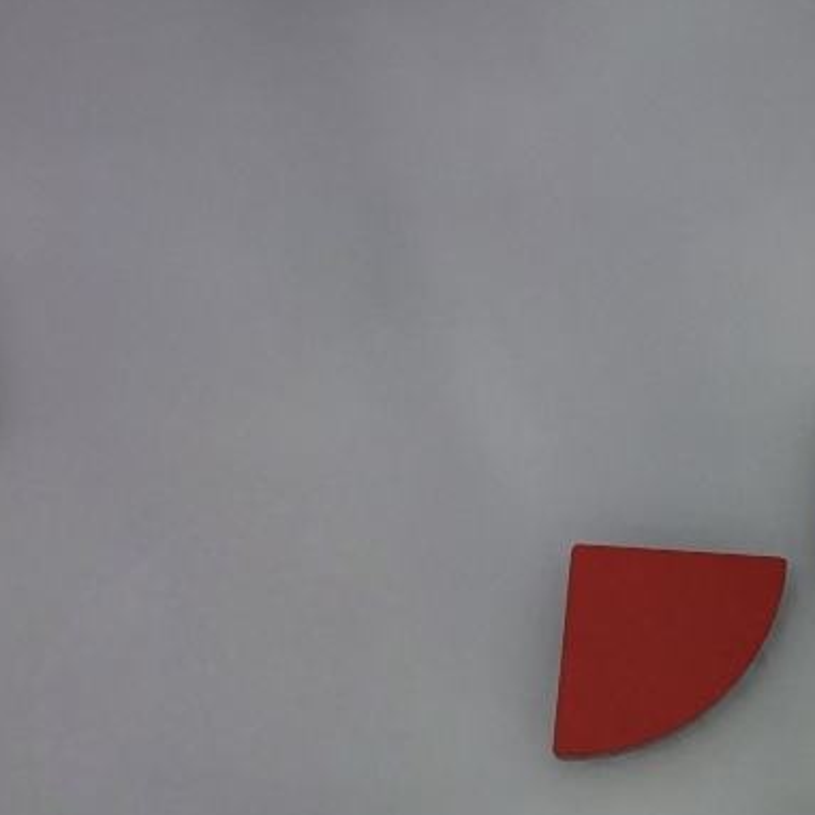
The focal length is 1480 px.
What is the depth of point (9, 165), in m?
0.199
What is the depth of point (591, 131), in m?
0.195
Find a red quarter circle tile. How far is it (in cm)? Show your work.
Pixel: (636, 662)
Edge pixels: (663, 741), (677, 550)
Size in pixels = √((677 − 663)² + (741 − 550)²) = 192 px
Actual size ≈ 2.2 cm
Depth = focal length × actual size ÷ size in pixels = 1480 × 2.2 ÷ 192 = 17.0 cm
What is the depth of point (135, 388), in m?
0.187
